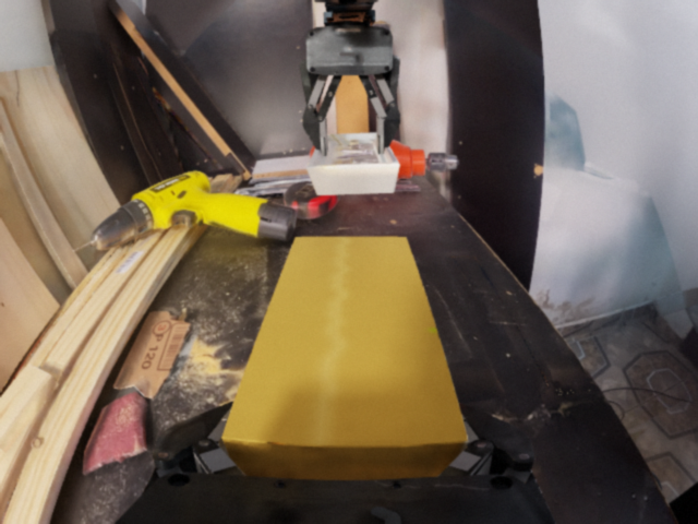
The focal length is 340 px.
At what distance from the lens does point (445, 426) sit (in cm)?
10.5

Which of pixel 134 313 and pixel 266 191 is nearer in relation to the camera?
pixel 134 313

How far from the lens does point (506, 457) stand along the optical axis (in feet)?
0.292

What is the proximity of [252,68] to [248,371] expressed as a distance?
68.1 cm

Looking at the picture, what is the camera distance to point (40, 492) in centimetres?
9.9

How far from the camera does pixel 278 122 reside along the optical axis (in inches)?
25.99

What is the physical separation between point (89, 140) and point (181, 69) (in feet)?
0.892

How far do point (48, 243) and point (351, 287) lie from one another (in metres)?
0.313

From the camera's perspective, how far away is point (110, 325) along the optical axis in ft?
0.731

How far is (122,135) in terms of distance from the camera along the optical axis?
431 mm

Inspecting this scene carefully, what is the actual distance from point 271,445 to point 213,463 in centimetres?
2.1

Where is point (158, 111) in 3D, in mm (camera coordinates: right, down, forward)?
(-388, -305, 577)

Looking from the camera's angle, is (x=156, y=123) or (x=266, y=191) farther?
(x=156, y=123)

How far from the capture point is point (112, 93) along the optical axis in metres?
0.406

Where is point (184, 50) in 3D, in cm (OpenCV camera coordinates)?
(-35.6, -45.7, 58.4)

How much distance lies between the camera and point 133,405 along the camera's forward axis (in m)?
0.184
